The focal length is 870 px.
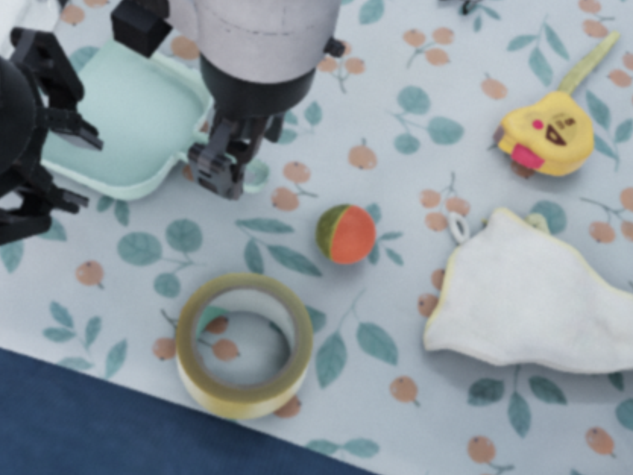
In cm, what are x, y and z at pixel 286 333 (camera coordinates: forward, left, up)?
(68.0, 2.4, -7.5)

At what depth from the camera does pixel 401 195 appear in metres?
0.754

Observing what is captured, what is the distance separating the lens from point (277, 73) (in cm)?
50.9

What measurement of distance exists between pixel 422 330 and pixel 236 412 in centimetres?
17.1

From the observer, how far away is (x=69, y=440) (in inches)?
24.99

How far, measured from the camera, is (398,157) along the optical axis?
77.0cm

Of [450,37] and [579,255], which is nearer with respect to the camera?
[579,255]

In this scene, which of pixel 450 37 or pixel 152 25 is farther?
pixel 450 37

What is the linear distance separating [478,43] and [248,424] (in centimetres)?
42.7

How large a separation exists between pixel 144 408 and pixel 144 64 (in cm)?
30.7

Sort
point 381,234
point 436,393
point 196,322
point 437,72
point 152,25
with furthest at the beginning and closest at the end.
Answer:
point 437,72 → point 381,234 → point 436,393 → point 196,322 → point 152,25

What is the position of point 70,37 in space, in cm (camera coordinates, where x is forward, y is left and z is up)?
(77.9, 21.6, 17.5)

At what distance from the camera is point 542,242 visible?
72.0 cm

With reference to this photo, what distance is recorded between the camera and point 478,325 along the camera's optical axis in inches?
26.88

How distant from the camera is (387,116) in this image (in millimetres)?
786

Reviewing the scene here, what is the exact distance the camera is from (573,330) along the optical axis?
684 millimetres

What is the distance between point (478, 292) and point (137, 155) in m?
0.306
